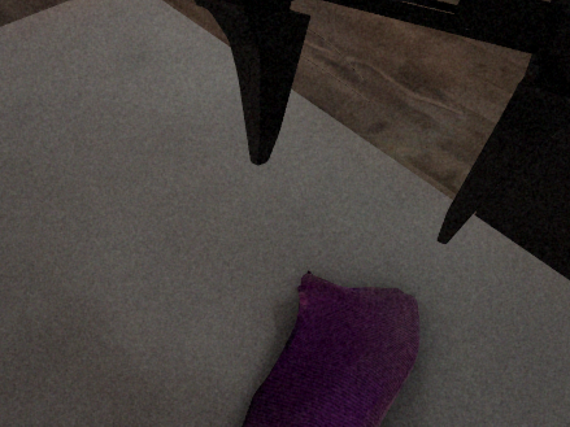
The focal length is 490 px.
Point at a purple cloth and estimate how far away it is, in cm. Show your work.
Position in the image: (378, 336)
Edge pixels: (285, 343), (401, 390)
Size in the image = √((401 - 285)² + (390 - 343)²) = 125 px
True size ≈ 7.4 cm
Distance from the camera = focal length · true size / size in the image = 490 · 7.4 / 125 = 29.0 cm
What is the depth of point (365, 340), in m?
0.308
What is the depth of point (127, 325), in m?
0.352
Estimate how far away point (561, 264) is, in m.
0.604
